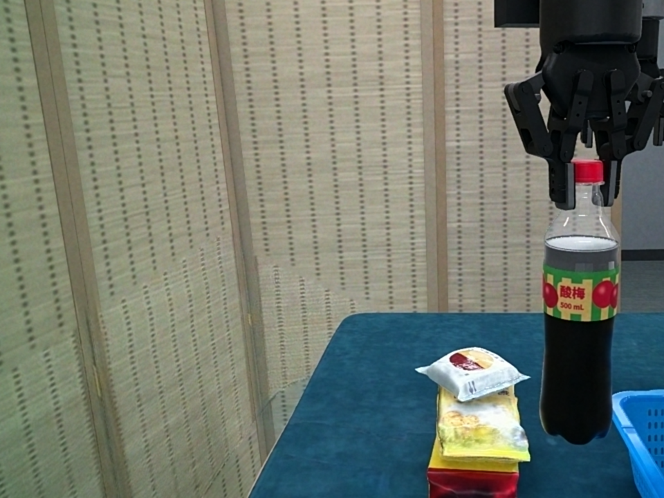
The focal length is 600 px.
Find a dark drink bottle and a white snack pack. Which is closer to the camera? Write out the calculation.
Dark drink bottle: pixel (570, 404), depth ~ 50.4 cm
White snack pack: pixel (467, 368), depth ~ 68.4 cm
Compare the depths: 50.4 < 68.4
Closer to the camera: dark drink bottle
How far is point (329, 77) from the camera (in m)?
1.405
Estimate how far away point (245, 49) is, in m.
1.379
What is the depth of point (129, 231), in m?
1.141
